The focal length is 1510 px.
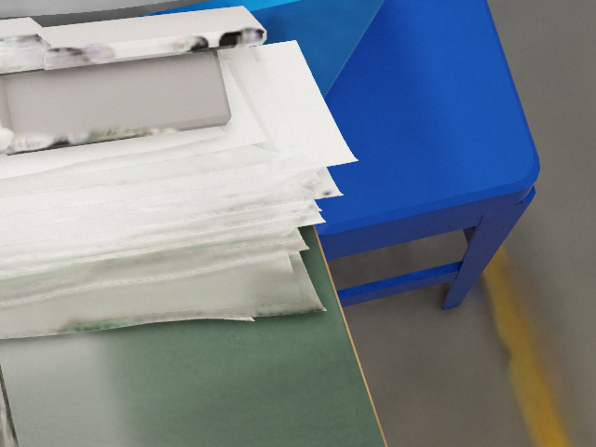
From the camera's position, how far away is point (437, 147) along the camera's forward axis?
153.5 centimetres

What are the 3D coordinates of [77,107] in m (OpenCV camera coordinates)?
(-0.153, -0.081, 1.049)

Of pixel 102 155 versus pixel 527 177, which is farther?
pixel 527 177

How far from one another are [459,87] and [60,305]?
604 millimetres

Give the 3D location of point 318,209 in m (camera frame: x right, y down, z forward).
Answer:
(0.015, -0.010, 1.147)

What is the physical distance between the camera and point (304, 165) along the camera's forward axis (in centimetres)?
112.0

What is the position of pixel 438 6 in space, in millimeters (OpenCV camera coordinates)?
(147, -227, 1580)

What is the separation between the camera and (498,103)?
156.2 cm

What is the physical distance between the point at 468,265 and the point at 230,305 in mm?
696

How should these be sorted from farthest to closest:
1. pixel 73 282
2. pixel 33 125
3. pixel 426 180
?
1. pixel 426 180
2. pixel 73 282
3. pixel 33 125

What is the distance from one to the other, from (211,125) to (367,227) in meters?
0.464

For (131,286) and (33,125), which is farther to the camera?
(131,286)

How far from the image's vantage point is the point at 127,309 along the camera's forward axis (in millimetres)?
1113

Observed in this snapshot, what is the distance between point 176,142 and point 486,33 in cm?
60.1

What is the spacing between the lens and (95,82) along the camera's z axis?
1058mm

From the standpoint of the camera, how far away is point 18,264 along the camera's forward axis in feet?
3.551

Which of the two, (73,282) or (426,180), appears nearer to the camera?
(73,282)

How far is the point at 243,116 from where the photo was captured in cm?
109.1

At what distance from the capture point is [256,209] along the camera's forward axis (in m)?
1.133

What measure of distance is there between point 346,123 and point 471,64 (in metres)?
0.153

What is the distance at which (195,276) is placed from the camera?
1126 millimetres

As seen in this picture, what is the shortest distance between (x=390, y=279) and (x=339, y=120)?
1.014 feet

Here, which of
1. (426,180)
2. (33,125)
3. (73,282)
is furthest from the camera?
(426,180)
